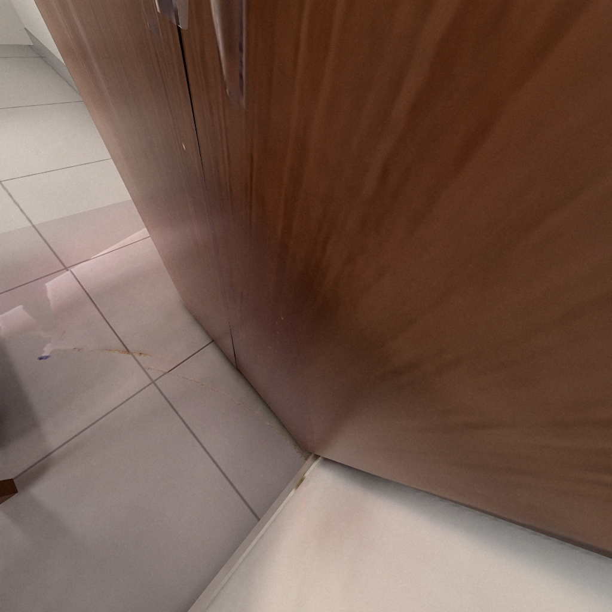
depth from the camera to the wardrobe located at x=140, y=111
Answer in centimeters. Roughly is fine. Around 24 cm.
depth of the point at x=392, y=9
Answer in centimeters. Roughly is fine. Around 7 cm.
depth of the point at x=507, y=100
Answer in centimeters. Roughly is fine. Around 6 cm.
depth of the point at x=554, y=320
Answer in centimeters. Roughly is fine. Around 8 cm.
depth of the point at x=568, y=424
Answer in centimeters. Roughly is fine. Around 10 cm.
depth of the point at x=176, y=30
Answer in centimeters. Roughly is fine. Around 14 cm.
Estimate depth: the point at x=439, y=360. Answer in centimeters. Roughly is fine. Maybe 13 cm.
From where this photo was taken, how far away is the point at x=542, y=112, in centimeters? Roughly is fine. It's 6 cm away.
